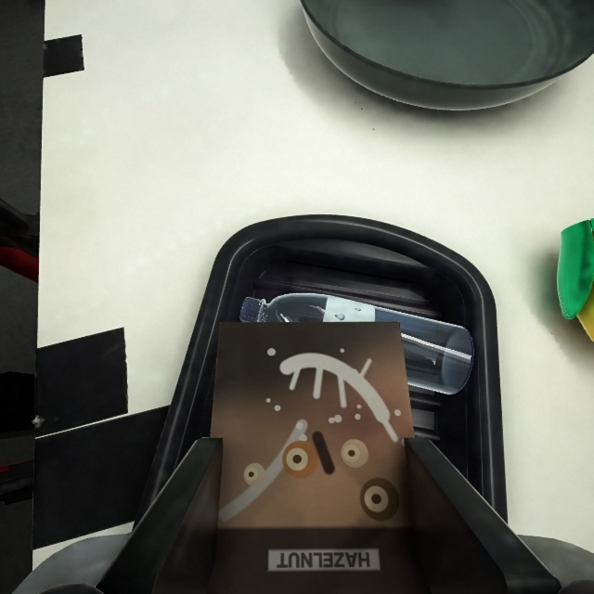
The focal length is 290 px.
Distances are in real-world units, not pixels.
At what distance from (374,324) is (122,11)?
1.305ft

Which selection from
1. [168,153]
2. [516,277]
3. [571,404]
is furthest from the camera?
[168,153]

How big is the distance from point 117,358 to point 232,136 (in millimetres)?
181

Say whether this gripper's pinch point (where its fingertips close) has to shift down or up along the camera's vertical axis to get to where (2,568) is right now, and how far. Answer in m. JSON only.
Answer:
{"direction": "down", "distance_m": 0.656}

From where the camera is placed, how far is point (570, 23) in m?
0.26

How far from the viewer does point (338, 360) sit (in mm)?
76

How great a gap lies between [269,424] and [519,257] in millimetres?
208

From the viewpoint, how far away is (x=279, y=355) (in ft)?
0.25

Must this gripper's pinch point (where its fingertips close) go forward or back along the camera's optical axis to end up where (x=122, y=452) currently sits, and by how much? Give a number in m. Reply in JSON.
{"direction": "forward", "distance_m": 0.082}

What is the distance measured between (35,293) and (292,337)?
4.254 ft

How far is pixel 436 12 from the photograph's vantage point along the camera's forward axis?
0.28m

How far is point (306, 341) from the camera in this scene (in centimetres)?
7.7

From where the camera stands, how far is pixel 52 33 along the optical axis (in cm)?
27.2

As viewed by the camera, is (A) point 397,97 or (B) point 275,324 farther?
(A) point 397,97

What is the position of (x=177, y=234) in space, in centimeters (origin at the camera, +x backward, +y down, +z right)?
(-20.1, -4.3, -8.1)

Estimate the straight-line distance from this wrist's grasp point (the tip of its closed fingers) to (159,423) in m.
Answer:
0.12

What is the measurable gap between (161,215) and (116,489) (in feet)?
0.54

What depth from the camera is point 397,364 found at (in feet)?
0.25

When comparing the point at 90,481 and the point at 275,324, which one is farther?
the point at 90,481

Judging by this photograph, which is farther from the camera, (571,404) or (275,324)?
(571,404)

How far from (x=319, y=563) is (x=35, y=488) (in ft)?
0.56

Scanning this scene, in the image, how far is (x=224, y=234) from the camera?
201mm

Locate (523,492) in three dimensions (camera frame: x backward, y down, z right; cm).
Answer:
(-15.1, 10.0, 11.6)

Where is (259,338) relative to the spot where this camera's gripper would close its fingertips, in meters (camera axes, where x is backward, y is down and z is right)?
(-0.004, -0.033, -0.014)

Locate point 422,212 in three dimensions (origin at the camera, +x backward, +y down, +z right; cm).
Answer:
(-20.9, -6.0, 8.9)

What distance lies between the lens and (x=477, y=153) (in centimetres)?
22.7

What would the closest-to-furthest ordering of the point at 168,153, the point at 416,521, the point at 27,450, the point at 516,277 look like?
the point at 416,521 < the point at 516,277 < the point at 168,153 < the point at 27,450
